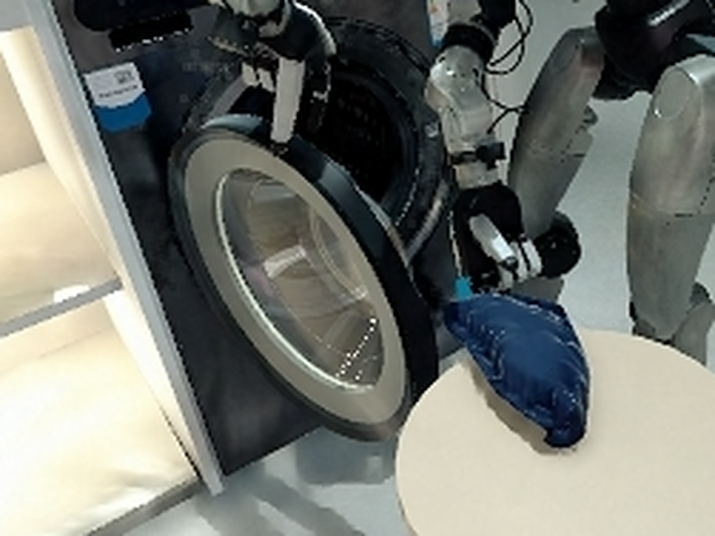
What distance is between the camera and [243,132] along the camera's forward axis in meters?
0.92

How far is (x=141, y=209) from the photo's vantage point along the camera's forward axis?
1174 mm

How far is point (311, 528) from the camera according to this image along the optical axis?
132.4cm

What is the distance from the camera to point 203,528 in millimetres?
1373

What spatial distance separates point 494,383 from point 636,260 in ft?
0.88

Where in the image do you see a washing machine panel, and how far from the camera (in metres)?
(123, 32), 1.085 metres

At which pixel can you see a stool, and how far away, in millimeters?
(665, 457), 710 millimeters

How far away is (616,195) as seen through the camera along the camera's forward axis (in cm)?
199.4

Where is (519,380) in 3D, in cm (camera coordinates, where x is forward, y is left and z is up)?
(76.3, -15.6, -10.7)

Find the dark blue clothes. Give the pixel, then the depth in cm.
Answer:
(497, 337), 81.9 cm

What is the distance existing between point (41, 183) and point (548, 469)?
3.748 ft

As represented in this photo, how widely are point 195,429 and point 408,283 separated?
60.7 centimetres

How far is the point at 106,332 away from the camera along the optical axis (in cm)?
182.4

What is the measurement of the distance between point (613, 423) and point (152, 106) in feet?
2.39

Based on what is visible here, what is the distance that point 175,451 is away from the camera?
4.816 feet

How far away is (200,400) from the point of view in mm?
1355

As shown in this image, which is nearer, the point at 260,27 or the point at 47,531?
the point at 260,27

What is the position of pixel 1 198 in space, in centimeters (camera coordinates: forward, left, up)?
(151.3, 61.1, 12.8)

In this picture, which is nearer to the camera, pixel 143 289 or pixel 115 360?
pixel 143 289

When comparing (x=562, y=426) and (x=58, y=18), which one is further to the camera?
(x=58, y=18)

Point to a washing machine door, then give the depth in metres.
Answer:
(263, 277), 1.020 metres
